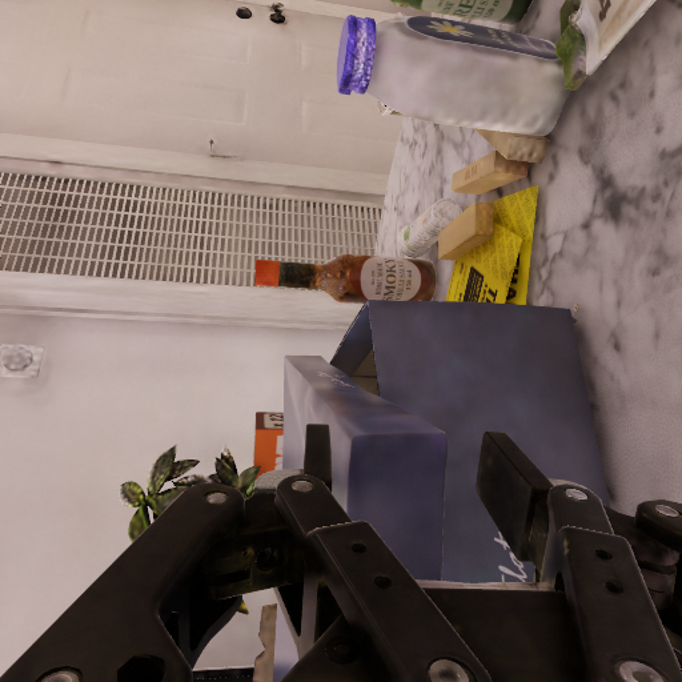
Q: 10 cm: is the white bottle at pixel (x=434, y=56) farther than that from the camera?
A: Yes.
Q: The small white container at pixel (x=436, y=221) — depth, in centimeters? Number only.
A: 45
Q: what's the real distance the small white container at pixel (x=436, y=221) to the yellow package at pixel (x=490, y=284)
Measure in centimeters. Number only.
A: 9
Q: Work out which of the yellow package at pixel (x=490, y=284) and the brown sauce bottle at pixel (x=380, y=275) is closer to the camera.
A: yellow package
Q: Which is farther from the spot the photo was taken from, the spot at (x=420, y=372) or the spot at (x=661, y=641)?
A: spot at (x=420, y=372)
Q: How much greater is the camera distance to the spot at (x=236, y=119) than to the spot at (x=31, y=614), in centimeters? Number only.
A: 79
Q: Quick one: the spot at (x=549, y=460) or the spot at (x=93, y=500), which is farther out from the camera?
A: spot at (x=93, y=500)
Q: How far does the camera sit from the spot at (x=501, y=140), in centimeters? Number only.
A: 34
